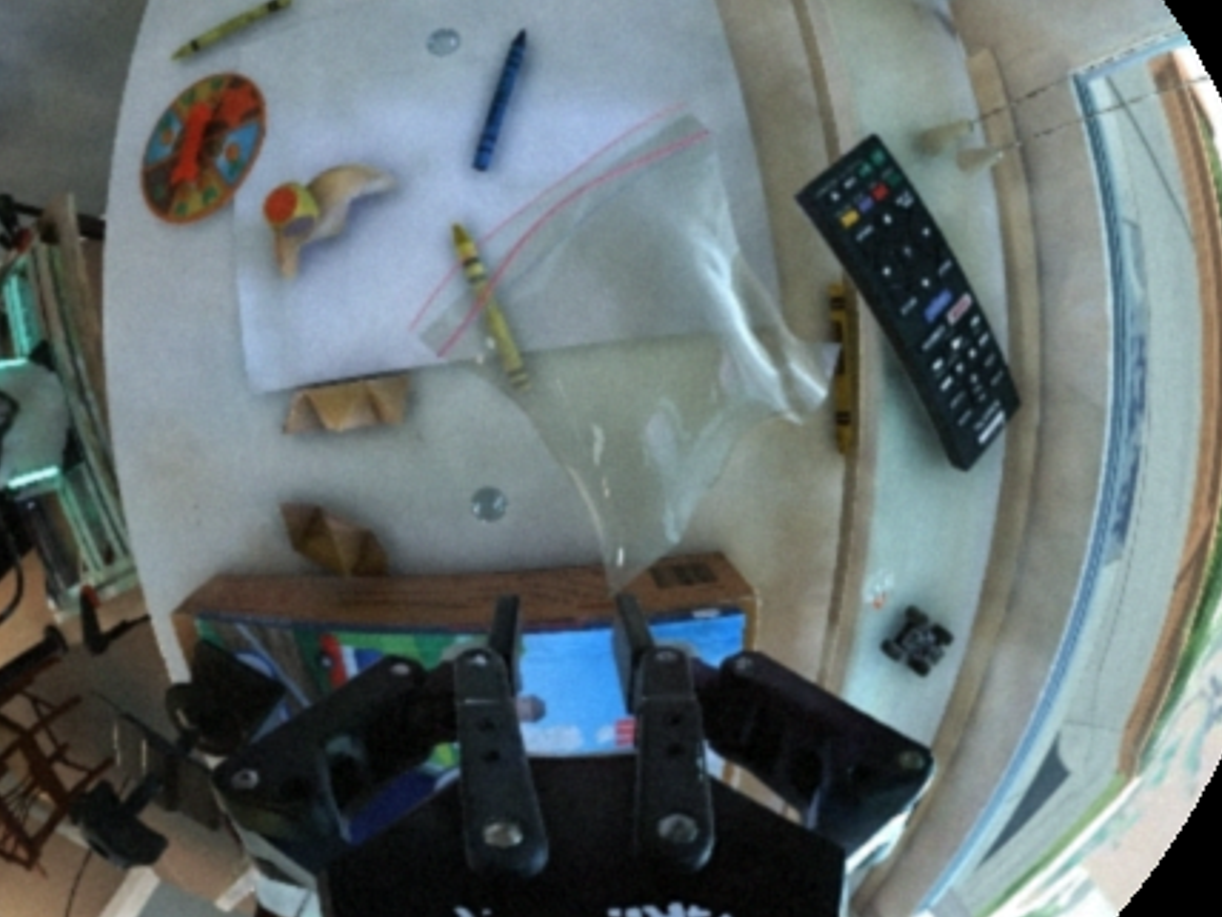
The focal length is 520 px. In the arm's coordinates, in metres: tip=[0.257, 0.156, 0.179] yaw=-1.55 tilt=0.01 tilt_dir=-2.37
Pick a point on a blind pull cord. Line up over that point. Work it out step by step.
Blind pull cord: at (937, 144)
Spot straight below the gripper: (558, 526)
Offset right in the picture ≈ 0.152 m
Offset up in the picture ≈ 0.177 m
Picture right, in the arm's axes = (cos(yaw), sin(yaw)) = (cos(-1.55), sin(-1.55)) = (0.021, -1.000)
Picture up, in the arm's axes = (-sin(yaw), cos(yaw)) = (1.000, 0.021)
Move = offset right * picture right + offset up * picture up = 0.152 * (0.021, -1.000) + 0.177 * (1.000, 0.021) = (0.180, -0.148) m
Target = tip + move = (0.257, 0.156) + (0.180, -0.148) = (0.437, 0.008) m
Length of the move = sqrt(0.180^2 + (-0.148)^2) = 0.233 m
Already lined up (within 0.02 m)? 0.233 >= 0.02, so no
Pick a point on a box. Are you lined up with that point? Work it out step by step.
Box: at (258, 592)
Spot straight below the gripper: (558, 526)
Offset right in the picture ≈ -0.160 m
Offset up in the picture ≈ -0.035 m
Picture right, in the arm's axes = (cos(yaw), sin(yaw)) = (cos(-1.55), sin(-1.55)) = (0.021, -1.000)
Picture up, in the arm's axes = (-sin(yaw), cos(yaw)) = (1.000, 0.021)
Move = offset right * picture right + offset up * picture up = -0.160 * (0.021, -1.000) + (-0.035) * (1.000, 0.021) = (-0.038, 0.159) m
Target = tip + move = (0.257, 0.156) + (-0.038, 0.159) = (0.219, 0.315) m
Length of the move = sqrt((-0.038)^2 + 0.159^2) = 0.163 m
Lined up (within 0.02 m)? 0.163 >= 0.02, so no
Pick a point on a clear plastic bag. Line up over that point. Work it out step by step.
Clear plastic bag: at (563, 307)
Spot straight below the gripper: (558, 526)
Offset right in the picture ≈ 0.000 m
Offset up in the picture ≈ 0.102 m
Picture right, in the arm's axes = (cos(yaw), sin(yaw)) = (cos(-1.55), sin(-1.55)) = (0.021, -1.000)
Picture up, in the arm's axes = (-sin(yaw), cos(yaw)) = (1.000, 0.021)
Move = offset right * picture right + offset up * picture up = 0.000 * (0.021, -1.000) + 0.102 * (1.000, 0.021) = (0.102, 0.002) m
Target = tip + move = (0.257, 0.156) + (0.102, 0.002) = (0.359, 0.158) m
Length of the move = sqrt(0.102^2 + 0.002^2) = 0.102 m
Already lined up (within 0.02 m)? 0.102 >= 0.02, so no
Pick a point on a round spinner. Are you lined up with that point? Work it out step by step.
Round spinner: at (226, 124)
Spot straight below the gripper: (558, 526)
Offset right in the picture ≈ -0.188 m
Offset up in the picture ≈ 0.226 m
Picture right, in the arm's axes = (cos(yaw), sin(yaw)) = (cos(-1.55), sin(-1.55)) = (0.021, -1.000)
Picture up, in the arm's axes = (-sin(yaw), cos(yaw)) = (1.000, 0.021)
Move = offset right * picture right + offset up * picture up = -0.188 * (0.021, -1.000) + 0.226 * (1.000, 0.021) = (0.222, 0.193) m
Target = tip + move = (0.257, 0.156) + (0.222, 0.193) = (0.479, 0.349) m
Length of the move = sqrt(0.222^2 + 0.193^2) = 0.294 m
Lined up (within 0.02 m)? 0.294 >= 0.02, so no
